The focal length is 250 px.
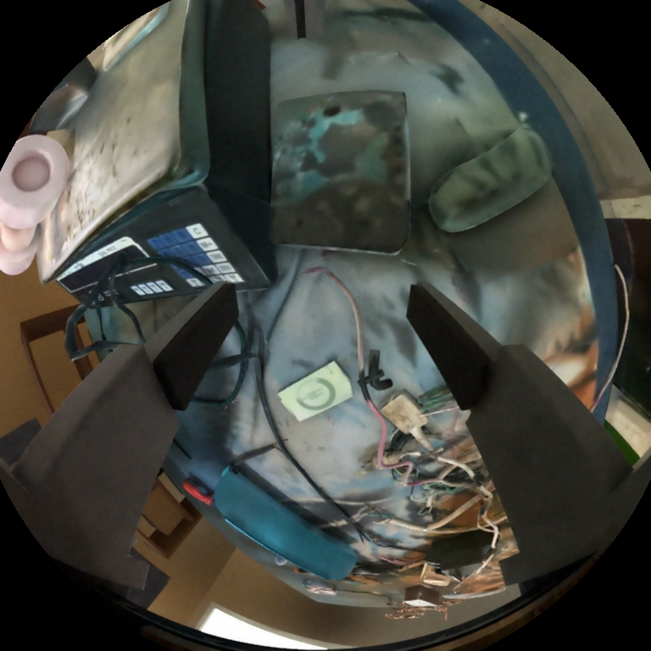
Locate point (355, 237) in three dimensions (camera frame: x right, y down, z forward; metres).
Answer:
(0.017, -0.049, 0.131)

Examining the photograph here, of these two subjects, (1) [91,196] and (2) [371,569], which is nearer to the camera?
(1) [91,196]

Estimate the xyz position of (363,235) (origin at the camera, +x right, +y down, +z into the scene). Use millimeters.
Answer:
(21, -50, 130)

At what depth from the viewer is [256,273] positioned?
16.8 cm

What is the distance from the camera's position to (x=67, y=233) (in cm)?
11.4

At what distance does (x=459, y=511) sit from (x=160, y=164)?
13.96 inches

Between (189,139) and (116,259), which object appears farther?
(116,259)

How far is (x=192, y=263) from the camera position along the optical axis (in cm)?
16.0

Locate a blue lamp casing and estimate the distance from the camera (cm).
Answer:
(296, 531), 23.7 cm

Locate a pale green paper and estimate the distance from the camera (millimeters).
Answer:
(329, 381), 202 millimeters

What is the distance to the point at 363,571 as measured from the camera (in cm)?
28.6

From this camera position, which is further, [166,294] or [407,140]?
[166,294]

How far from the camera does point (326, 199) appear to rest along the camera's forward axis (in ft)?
0.427

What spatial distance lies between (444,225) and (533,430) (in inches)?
5.97

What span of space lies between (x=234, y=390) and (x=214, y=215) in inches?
6.76

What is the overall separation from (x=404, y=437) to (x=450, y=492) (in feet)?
0.289

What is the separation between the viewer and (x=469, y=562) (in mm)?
171

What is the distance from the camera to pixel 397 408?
0.190 metres

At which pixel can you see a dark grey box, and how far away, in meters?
(316, 182), 0.129 meters

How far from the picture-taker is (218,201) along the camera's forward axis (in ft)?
0.376
